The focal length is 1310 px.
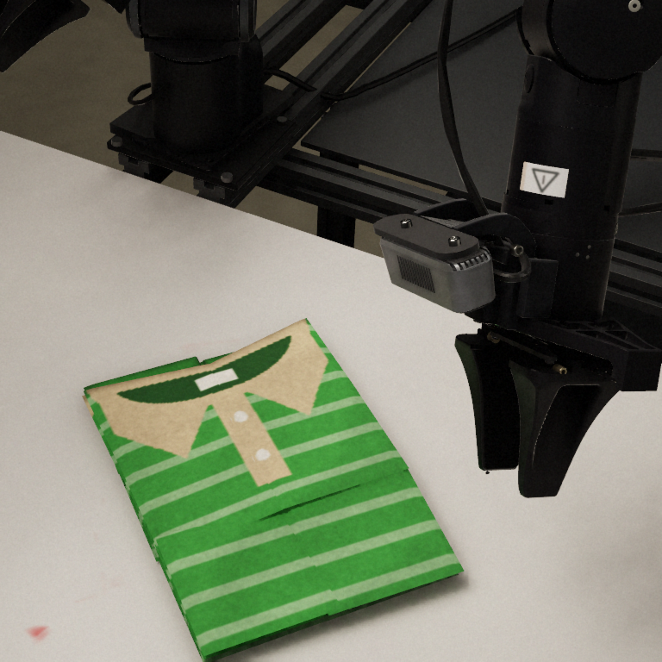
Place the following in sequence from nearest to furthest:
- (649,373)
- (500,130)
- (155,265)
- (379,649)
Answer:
(649,373)
(379,649)
(155,265)
(500,130)

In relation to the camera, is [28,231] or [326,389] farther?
[28,231]

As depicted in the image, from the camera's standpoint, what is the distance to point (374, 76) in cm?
123.5

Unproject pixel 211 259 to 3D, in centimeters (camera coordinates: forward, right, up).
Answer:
(100.5, -9.2, 5.5)

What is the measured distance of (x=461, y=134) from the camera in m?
1.166

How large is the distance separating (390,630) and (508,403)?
0.165 m

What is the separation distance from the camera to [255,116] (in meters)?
1.102

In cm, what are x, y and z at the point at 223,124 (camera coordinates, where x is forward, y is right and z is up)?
(105.3, -8.6, 16.6)

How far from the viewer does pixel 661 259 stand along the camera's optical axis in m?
1.381

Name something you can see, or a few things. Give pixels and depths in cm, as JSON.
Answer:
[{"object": "polo shirt", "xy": [267, 545], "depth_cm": 77.5}]

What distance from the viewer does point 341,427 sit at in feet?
2.756

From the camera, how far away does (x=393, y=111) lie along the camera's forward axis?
1.190 m

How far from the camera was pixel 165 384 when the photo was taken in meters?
0.869

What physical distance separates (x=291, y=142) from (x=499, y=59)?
25.2cm

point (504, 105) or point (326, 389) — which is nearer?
point (326, 389)

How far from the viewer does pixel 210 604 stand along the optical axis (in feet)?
2.441

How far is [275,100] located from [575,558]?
1.672 feet

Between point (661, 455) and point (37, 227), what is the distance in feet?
1.654
